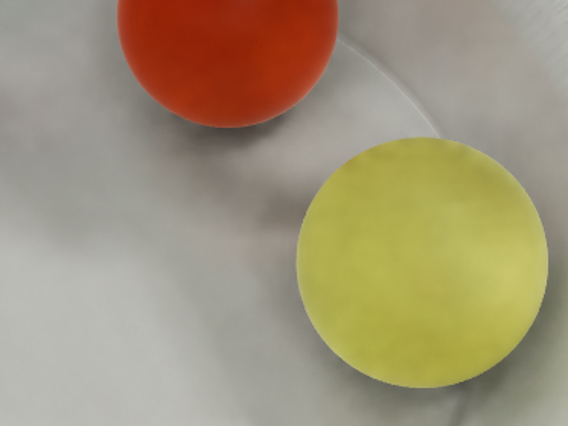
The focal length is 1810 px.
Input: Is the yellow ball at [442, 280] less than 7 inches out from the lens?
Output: No.
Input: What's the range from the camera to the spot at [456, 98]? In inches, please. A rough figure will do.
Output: 13 inches.
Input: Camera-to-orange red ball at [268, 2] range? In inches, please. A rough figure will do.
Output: 12 inches.
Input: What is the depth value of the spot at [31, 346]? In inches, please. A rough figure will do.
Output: 12 inches.
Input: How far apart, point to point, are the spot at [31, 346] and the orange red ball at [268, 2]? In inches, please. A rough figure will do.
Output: 3 inches.
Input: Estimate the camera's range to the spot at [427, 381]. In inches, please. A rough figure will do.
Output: 11 inches.
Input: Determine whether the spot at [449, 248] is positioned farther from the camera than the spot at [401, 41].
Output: No.
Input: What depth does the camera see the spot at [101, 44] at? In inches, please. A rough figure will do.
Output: 14 inches.
